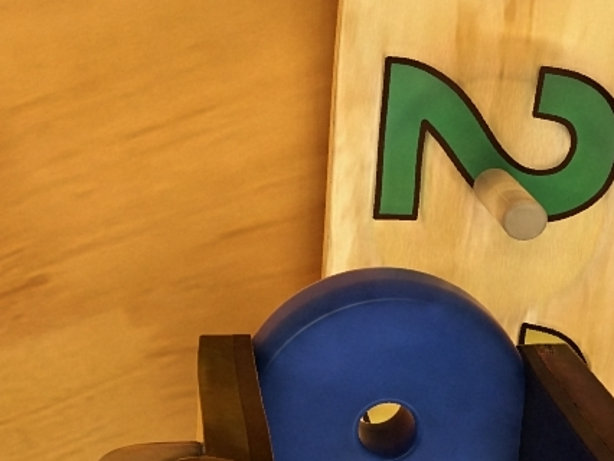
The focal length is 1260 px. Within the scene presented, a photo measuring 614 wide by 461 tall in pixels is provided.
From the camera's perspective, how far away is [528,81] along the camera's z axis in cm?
21.6

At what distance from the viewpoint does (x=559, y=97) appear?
0.22 m

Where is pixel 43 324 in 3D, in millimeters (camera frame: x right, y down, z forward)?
(-49, 18, 232)

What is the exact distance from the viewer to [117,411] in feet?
0.78

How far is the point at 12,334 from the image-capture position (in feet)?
0.76

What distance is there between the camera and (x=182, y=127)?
224mm

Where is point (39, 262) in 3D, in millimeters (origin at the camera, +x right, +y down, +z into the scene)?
(-49, 6, 228)

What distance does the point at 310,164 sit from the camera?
0.750ft

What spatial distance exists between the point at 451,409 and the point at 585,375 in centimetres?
1.7

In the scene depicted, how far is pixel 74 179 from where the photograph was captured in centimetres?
22.4

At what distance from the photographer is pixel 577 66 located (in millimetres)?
217

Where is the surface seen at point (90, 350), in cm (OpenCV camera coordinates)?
(-4.0, 2.2, 23.4)

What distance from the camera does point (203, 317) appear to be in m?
0.23
